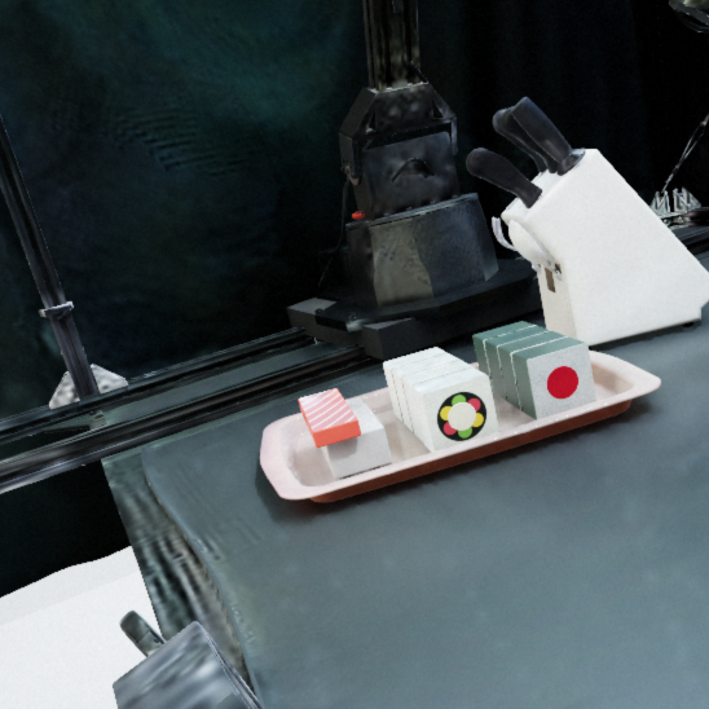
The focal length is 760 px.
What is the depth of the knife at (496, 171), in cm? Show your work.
True size ≈ 5.6 cm
Edges: (468, 154), (539, 197)
Apparent size = √((539 − 468)² + (197 − 154)²) = 83 px
Depth = focal length × true size ÷ apparent size = 760 × 5.6 ÷ 83 = 51.3 cm
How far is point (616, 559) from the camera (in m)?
0.28
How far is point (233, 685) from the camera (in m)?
0.18
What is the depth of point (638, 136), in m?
0.95
